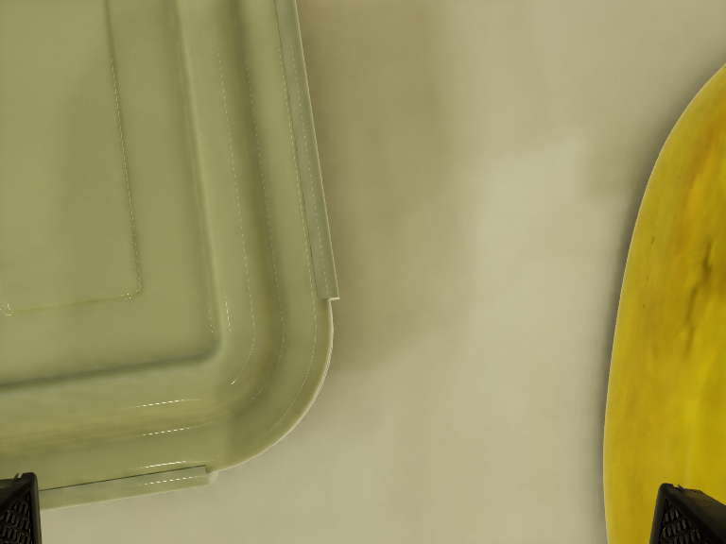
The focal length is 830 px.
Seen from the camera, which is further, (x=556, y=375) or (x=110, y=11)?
(x=556, y=375)

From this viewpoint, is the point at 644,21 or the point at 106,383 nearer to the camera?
the point at 106,383

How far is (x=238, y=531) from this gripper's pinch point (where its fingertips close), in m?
0.104

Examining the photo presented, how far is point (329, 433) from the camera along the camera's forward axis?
0.220 m

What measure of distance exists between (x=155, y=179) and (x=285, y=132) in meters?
0.028

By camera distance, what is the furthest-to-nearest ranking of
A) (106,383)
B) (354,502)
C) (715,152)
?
(354,502) > (715,152) > (106,383)

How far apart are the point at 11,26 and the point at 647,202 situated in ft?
0.502

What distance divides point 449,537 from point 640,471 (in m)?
0.054

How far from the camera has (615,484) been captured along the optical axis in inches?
7.88

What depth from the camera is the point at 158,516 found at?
0.217m

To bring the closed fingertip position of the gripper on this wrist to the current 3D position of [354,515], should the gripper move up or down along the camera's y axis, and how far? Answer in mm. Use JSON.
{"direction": "down", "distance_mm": 24}

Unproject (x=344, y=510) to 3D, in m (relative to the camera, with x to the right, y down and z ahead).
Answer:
(-0.005, 0.062, 0.218)

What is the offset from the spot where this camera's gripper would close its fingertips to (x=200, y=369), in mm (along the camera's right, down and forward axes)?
(-28, -21, 38)

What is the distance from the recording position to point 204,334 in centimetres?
16.3

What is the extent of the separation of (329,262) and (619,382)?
84mm

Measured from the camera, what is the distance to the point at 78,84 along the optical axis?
0.548ft

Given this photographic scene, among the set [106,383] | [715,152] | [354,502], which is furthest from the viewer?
[354,502]

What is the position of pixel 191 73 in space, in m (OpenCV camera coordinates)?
(-0.034, -0.039, 0.165)

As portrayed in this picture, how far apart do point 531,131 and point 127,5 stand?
0.370 feet

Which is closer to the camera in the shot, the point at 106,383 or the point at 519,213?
the point at 106,383

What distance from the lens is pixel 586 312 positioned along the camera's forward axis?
22.4 cm

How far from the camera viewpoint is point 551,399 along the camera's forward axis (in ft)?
0.728

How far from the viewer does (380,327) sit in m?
0.223

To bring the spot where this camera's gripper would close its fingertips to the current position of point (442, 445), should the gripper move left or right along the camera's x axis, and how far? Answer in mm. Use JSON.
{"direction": "right", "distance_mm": 24}

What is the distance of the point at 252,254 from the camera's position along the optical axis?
0.162 meters

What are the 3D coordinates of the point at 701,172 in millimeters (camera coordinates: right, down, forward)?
(80, -23, 197)
